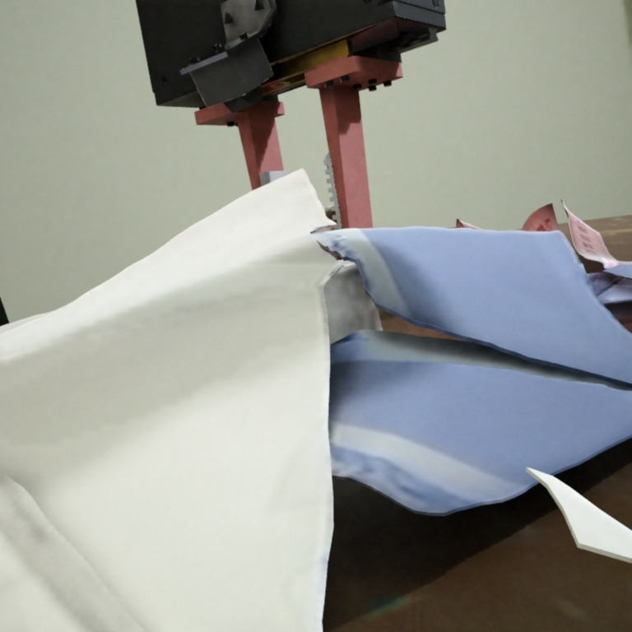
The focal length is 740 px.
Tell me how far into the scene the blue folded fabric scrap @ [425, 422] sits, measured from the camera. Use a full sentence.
From the viewpoint of this photo, the blue folded fabric scrap @ [425, 422] is 15.7 centimetres away.

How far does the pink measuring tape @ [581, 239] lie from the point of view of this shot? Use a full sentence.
The range from the camera to the pink measuring tape @ [581, 239] is 34.9 centimetres.

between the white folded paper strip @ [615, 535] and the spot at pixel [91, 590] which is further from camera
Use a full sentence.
Of the two, the white folded paper strip @ [615, 535] and the spot at pixel [91, 590], the farther is the spot at pixel [91, 590].

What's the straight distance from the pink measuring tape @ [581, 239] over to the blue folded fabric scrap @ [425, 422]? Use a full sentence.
The pink measuring tape @ [581, 239] and the blue folded fabric scrap @ [425, 422] sit about 22.6 centimetres from each other.

